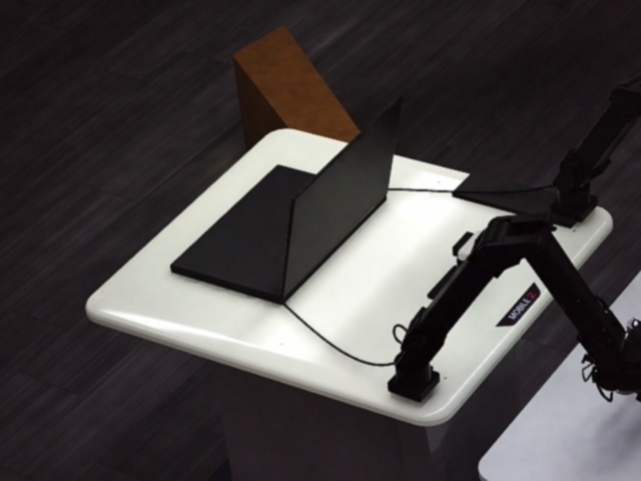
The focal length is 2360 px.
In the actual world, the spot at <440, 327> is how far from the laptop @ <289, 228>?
~0.40 m
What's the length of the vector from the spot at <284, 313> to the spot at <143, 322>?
~0.27 m
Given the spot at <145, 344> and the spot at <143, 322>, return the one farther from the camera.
the spot at <145, 344>
